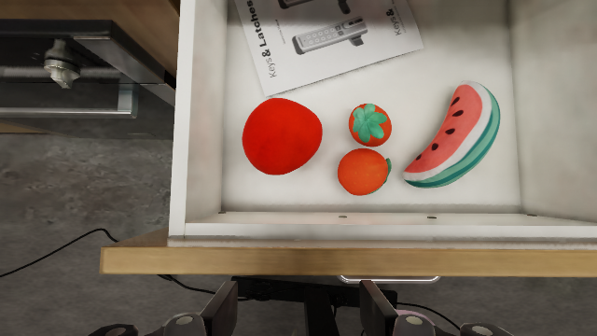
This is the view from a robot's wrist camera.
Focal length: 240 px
how far past the watermelon plush toy seen at (445, 151) is the oven knob seen at (65, 71), depth-wise
Report lengths in meters. Digits only.
0.086
how far past pixel (378, 226) is the fruit plush toy seen at (370, 173), depth-wise
Report lengths in meters. Digits only.
0.052
how far past the red plush toy seen at (284, 147) is pixel (299, 200), depth-wise
Report lengths in meters. Digits only.
0.081
what is distance of pixel (227, 154) to the camera
Report lengths in meters. Digits only.
0.298
